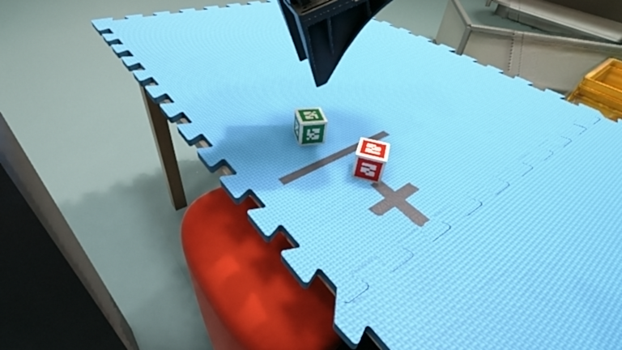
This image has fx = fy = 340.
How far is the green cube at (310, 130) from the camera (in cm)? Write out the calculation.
Physical size ~ 4.5 cm
Endpoints: (310, 107), (310, 145)
Apparent size = 145 - 107 = 38 px
Depth = focal length * physical size / apparent size = 340 * 4.5 / 38 = 40.3 cm
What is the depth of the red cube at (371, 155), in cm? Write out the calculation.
Physical size ~ 4.5 cm
Endpoints: (365, 180), (375, 140)
Apparent size = sqrt((375 - 365)**2 + (180 - 140)**2) = 41 px
Depth = focal length * physical size / apparent size = 340 * 4.5 / 41 = 37.3 cm
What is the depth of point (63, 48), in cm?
162.7
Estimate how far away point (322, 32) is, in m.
0.31
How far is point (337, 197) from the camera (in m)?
0.35
